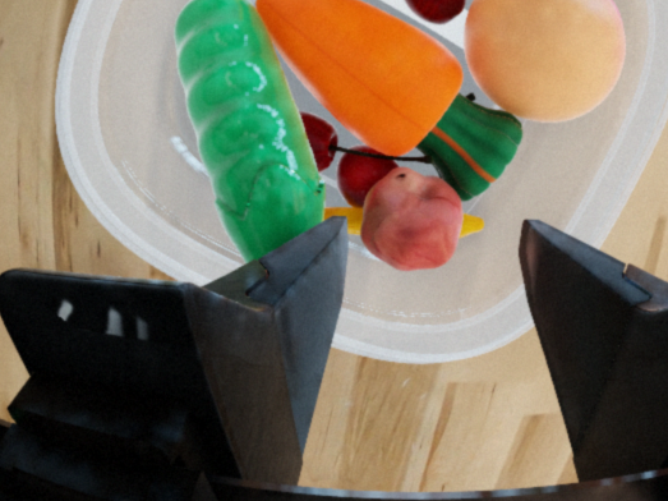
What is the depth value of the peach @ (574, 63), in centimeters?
about 10.7 cm
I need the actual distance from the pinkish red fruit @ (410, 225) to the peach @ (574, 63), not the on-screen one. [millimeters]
about 64 mm
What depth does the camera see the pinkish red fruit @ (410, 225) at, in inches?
about 5.0 in
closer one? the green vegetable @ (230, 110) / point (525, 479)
the green vegetable @ (230, 110)
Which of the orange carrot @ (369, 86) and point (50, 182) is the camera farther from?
point (50, 182)
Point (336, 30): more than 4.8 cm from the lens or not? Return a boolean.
true
